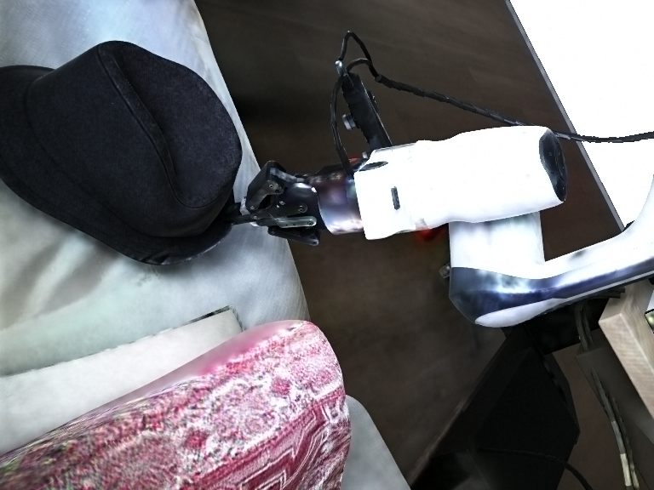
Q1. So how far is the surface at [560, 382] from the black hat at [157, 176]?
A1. About 1568 mm.

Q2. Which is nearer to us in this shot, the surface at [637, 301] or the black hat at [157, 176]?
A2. The black hat at [157, 176].

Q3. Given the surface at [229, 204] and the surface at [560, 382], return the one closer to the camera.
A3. The surface at [229, 204].

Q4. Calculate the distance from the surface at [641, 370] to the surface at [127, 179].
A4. About 550 mm.

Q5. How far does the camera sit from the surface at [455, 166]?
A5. About 627 mm.

